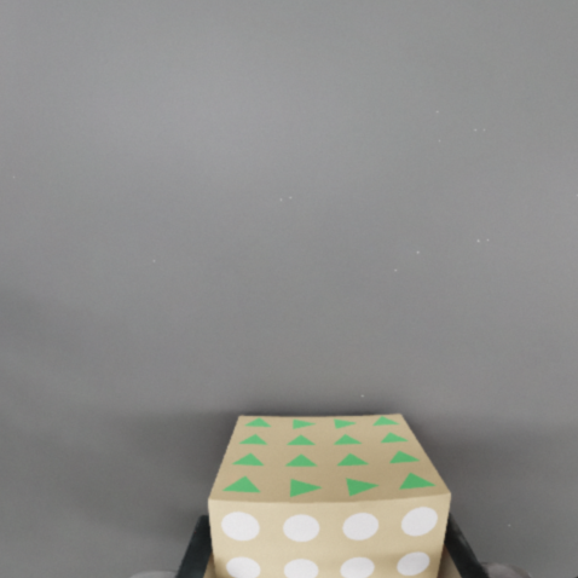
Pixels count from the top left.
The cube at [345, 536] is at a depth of 9.7 centimetres.
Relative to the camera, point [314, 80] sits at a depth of 15.1 centimetres.
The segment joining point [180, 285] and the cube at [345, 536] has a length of 10.3 centimetres.
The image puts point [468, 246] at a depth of 15.5 centimetres.
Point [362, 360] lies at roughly 16.0 centimetres from the camera.
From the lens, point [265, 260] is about 15.7 centimetres away.
